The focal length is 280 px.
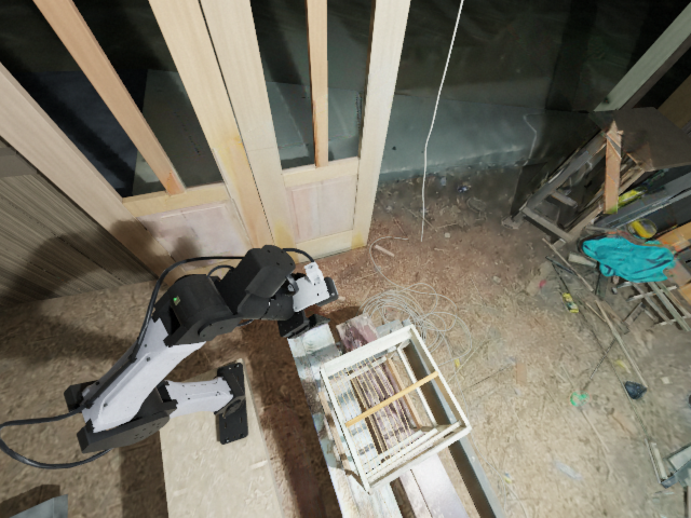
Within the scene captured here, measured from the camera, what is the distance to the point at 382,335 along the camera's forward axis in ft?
3.283

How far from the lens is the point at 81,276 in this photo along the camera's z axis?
148.6cm

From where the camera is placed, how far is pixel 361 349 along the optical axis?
575 mm

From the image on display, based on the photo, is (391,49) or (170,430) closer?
(170,430)

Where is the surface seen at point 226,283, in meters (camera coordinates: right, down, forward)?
(-0.170, 0.035, 0.425)

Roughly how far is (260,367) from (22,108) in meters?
1.155

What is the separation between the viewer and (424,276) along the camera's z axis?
5.668 ft

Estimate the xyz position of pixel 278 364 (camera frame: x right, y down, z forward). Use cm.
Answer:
(-31.6, 50.5, 139.0)

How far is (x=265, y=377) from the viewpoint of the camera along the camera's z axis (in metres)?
1.355

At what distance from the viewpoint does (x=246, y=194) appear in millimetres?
1212

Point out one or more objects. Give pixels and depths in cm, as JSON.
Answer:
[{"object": "pale wooden door panel", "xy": [327, 221], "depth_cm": 153.4}, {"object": "wooden stand", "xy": [651, 142], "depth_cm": 128.2}]

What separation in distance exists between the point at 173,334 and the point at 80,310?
1636 mm

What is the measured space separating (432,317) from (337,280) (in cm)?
59.0

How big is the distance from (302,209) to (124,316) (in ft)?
3.511

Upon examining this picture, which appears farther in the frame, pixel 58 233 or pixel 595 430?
pixel 595 430

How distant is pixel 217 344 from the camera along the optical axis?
4.818 ft

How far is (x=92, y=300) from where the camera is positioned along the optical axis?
1.580 m

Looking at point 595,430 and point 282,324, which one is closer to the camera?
point 282,324
